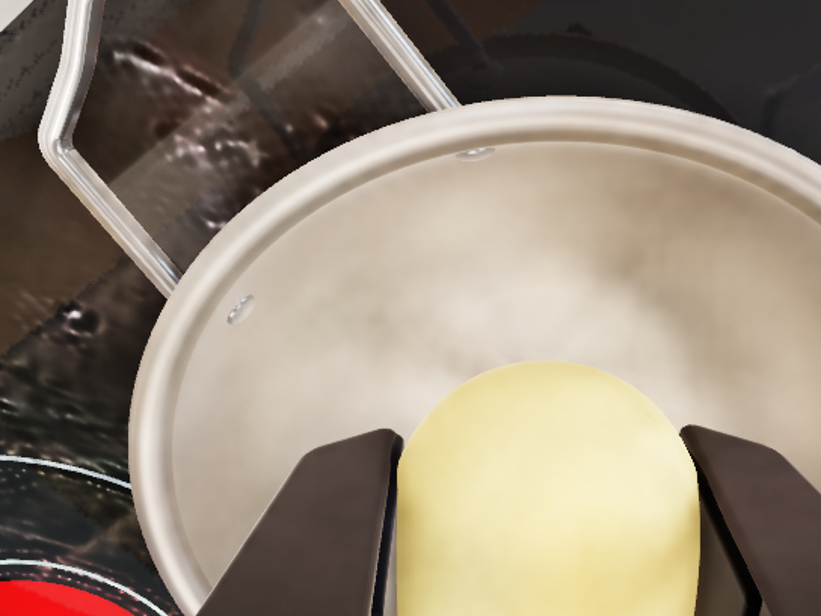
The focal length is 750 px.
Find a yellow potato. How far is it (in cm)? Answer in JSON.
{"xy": [528, 575], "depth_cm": 7.1}
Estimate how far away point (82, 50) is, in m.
0.070
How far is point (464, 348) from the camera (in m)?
0.114
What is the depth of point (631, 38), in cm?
9.5
